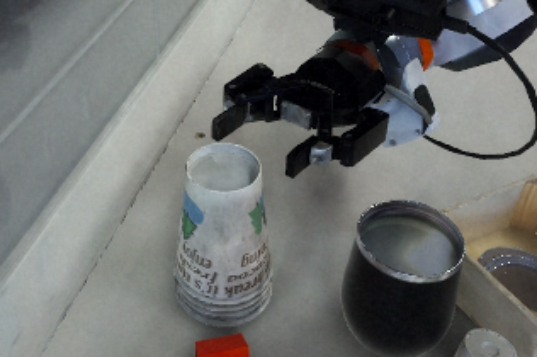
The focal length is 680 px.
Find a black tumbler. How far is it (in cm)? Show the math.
Position in the image: (403, 277)
Opposite edges: (383, 356), (421, 204)
Span in pixels = √((421 − 383)² + (356 − 204)²) = 157 px
Actual span ≈ 12.4 cm
Distance from the camera = focal length × actual span / span in pixels = 680 × 12.4 / 157 = 53.7 cm
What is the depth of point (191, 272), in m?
0.58
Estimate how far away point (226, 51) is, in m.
0.97
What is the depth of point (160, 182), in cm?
74.8
